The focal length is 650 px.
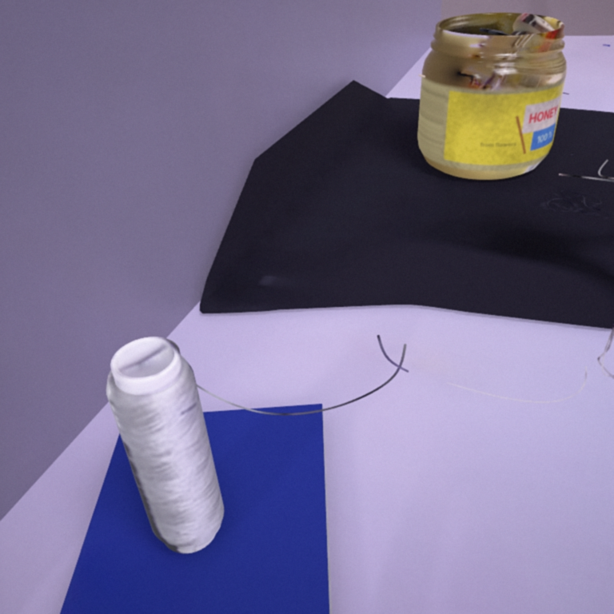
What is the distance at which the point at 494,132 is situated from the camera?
332mm

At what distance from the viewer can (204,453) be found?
14.6 centimetres

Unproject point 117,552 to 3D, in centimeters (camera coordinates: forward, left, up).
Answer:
(16.1, 4.7, -6.1)

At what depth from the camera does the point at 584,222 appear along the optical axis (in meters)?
0.310

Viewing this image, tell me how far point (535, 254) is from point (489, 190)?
0.071 meters

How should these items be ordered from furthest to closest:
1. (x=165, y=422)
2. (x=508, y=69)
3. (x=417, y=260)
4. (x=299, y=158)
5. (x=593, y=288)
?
(x=299, y=158)
(x=508, y=69)
(x=417, y=260)
(x=593, y=288)
(x=165, y=422)

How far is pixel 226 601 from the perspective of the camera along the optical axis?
0.149 metres

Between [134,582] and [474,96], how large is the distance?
271 mm

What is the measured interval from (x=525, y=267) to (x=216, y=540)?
18.2 centimetres

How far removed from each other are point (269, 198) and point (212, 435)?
0.152 m

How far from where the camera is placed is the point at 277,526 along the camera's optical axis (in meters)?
0.165

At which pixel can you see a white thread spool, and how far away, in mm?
[170,493], 144 mm

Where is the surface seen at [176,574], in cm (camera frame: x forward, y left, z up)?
(15.5, 3.1, -6.4)

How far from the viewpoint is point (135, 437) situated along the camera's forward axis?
0.135 meters

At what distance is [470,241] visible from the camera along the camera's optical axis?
30.1 centimetres

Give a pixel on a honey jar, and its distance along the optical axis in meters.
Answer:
[478, 124], 0.331 meters

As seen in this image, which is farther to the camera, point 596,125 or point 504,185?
point 596,125

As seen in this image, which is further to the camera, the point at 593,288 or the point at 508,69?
the point at 508,69

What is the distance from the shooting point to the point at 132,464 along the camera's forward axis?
14.3cm
